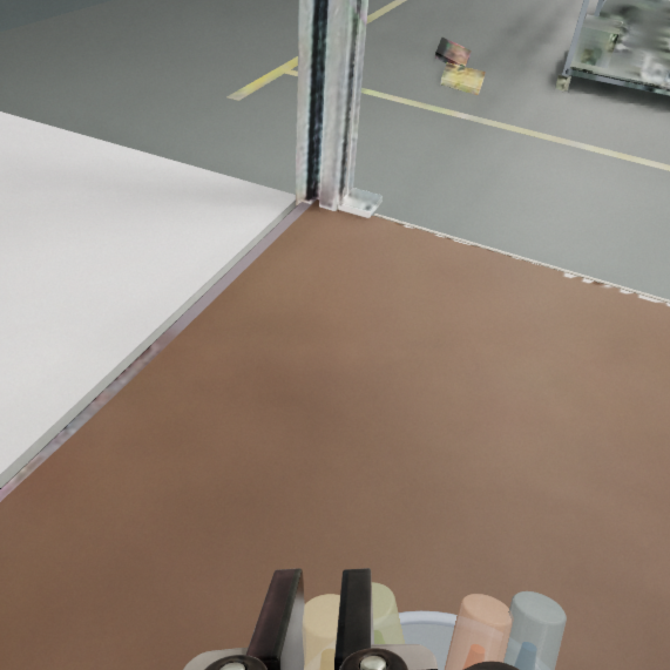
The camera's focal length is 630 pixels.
tool tip to the blue felt pen at x=535, y=642:
5.5 cm
